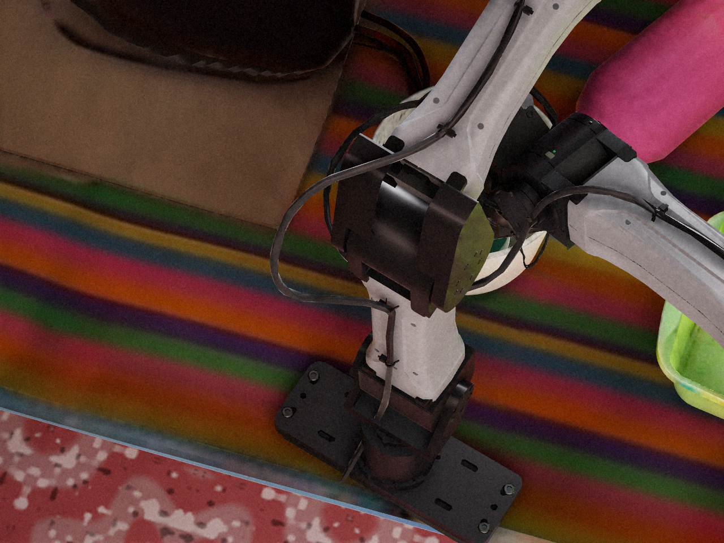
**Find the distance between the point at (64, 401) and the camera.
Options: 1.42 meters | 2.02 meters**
2.02 meters

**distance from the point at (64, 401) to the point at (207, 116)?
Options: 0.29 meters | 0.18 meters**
0.29 meters

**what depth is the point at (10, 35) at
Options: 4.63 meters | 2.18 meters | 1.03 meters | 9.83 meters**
2.18 meters

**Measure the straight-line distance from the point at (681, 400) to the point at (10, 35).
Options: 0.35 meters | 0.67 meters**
0.67 meters

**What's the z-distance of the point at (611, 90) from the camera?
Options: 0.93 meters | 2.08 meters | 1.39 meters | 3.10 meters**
2.08 meters

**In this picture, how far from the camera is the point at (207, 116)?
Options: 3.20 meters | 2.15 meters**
2.15 meters

